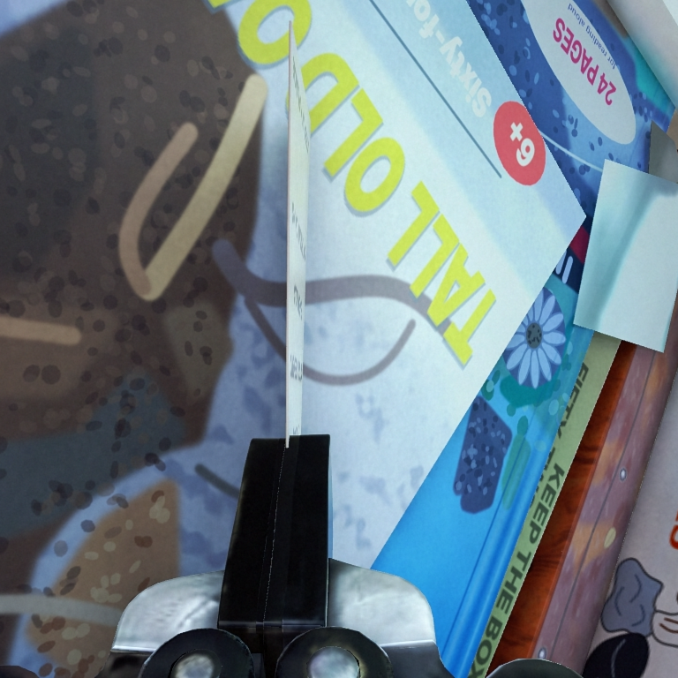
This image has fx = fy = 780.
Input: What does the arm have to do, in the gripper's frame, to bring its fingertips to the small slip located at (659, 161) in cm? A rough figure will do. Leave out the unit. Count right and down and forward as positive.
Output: [+11, -1, +16]
